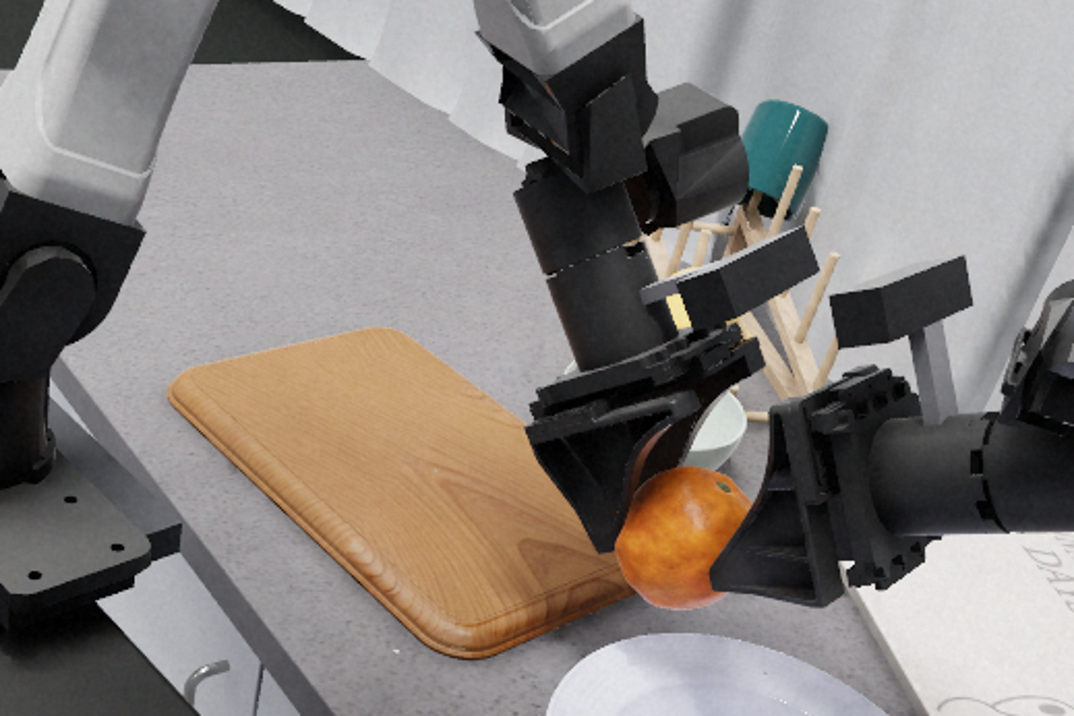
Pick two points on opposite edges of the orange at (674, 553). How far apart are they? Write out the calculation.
Physical span ≈ 8.0 cm
Edges: (660, 608), (699, 467)
Span in the image = √((699 − 660)² + (608 − 467)²) = 146 px
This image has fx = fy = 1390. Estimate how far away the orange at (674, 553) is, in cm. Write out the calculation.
Distance = focal length × physical span / span in the image = 1390 × 8.0 / 146 = 76.2 cm
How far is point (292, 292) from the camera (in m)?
1.18
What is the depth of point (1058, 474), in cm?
59.3
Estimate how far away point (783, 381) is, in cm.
117.8
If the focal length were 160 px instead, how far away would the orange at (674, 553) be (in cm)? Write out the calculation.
Distance = focal length × physical span / span in the image = 160 × 8.0 / 146 = 8.8 cm
